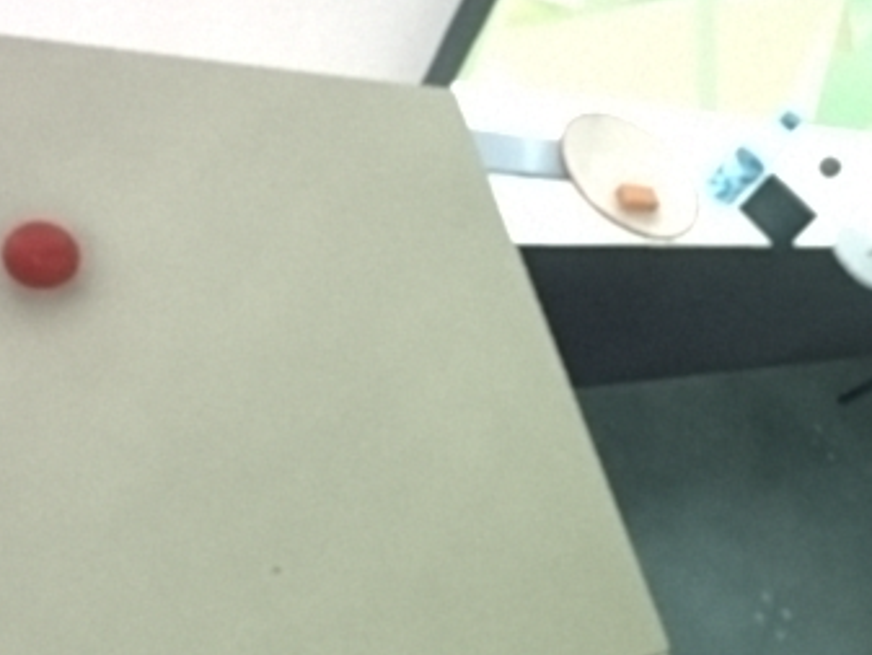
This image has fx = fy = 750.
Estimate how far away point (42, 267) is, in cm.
33.2
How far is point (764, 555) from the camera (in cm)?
149.1
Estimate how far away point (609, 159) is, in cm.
108.5
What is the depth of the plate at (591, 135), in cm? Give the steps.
True size ≈ 23.0 cm
Edge pixels: (565, 124), (693, 226)
Size in pixels = √((693 − 565)² + (226 − 124)²) = 164 px
Distance from the camera = focal length × true size / size in pixels = 750 × 23.0 / 164 = 105.2 cm
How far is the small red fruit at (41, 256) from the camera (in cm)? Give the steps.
True size ≈ 3.1 cm
Edge pixels: (41, 220), (41, 289)
Size in pixels = 289 − 220 = 69 px
Distance from the camera = focal length × true size / size in pixels = 750 × 3.1 / 69 = 33.7 cm
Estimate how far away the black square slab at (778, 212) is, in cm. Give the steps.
True size ≈ 9.6 cm
Edge pixels: (755, 189), (801, 235)
Size in pixels = √((801 − 755)² + (235 − 189)²) = 65 px
Distance from the camera = focal length × true size / size in pixels = 750 × 9.6 / 65 = 110.8 cm
